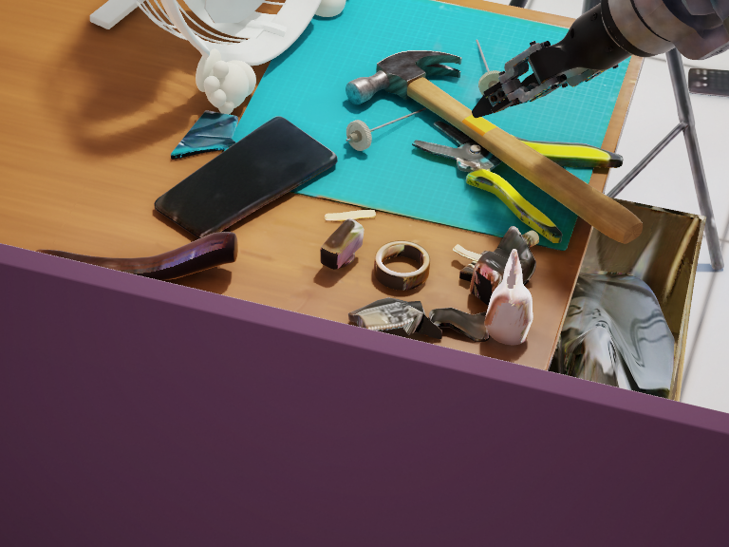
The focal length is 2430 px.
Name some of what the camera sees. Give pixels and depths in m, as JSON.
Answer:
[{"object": "yellow wire stripper", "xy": [477, 155], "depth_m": 2.075}, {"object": "black tripod", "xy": [682, 108], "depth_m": 2.531}, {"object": "black phone", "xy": [274, 154], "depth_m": 2.056}, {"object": "circuit board", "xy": [404, 319], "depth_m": 1.901}]

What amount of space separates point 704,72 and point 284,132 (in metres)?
0.955

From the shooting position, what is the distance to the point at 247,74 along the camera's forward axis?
2113mm

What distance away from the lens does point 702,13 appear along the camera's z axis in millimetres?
1840

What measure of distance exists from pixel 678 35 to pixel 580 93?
0.290 metres

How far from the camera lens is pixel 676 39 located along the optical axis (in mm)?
1881

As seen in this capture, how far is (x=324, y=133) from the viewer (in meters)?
2.097

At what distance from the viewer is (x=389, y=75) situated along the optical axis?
213.0cm

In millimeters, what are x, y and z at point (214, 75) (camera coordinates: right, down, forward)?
(-129, -170, 2093)

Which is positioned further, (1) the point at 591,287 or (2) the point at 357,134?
(1) the point at 591,287

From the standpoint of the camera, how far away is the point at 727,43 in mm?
1851

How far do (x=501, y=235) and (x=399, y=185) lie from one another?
0.102 meters

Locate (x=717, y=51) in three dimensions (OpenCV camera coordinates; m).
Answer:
(0.271, -0.170, 1.865)

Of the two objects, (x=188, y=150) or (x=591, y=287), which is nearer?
(x=188, y=150)

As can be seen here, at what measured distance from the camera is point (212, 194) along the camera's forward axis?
201.5 cm

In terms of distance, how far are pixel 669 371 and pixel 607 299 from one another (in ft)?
0.284

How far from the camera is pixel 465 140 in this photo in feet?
6.873
